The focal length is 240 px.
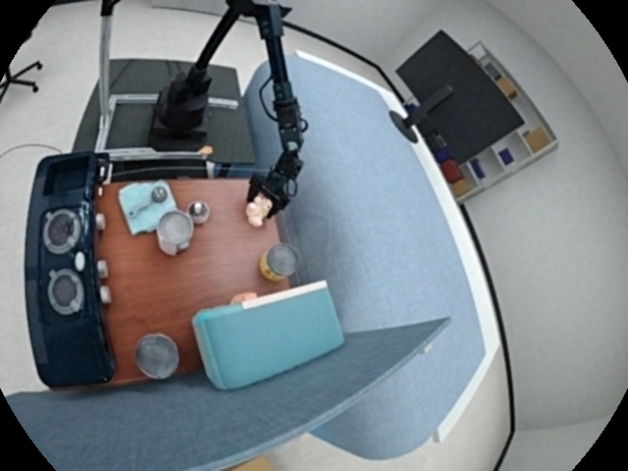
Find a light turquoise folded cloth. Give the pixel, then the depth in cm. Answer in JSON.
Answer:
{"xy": [128, 199], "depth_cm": 36.6}

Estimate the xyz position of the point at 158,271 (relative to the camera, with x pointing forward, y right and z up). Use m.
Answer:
(0.369, -0.281, -0.065)

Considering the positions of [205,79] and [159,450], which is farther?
[205,79]

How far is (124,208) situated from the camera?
35.6 cm

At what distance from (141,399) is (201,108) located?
565 mm

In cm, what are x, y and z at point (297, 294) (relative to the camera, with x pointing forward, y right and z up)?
(33.9, -2.3, -8.5)

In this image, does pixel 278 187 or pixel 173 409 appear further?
pixel 278 187

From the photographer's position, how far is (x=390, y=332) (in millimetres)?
333

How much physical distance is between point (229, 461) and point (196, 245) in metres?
0.394

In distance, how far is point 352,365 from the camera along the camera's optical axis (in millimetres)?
239

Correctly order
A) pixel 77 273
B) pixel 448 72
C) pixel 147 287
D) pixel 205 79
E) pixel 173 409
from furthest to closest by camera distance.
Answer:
pixel 448 72
pixel 205 79
pixel 147 287
pixel 77 273
pixel 173 409

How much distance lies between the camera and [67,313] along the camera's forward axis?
214mm

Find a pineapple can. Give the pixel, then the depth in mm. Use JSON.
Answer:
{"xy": [284, 256], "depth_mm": 467}

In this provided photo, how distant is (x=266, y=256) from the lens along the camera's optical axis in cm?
45.6

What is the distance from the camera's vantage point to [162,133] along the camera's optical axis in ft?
1.576

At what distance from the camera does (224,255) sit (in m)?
0.453

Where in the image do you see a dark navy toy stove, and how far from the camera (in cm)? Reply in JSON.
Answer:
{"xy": [60, 247], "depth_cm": 23.4}

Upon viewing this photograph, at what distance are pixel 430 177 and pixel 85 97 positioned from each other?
211.3 cm

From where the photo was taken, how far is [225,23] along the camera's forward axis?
10.85 inches

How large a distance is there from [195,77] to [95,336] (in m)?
0.503
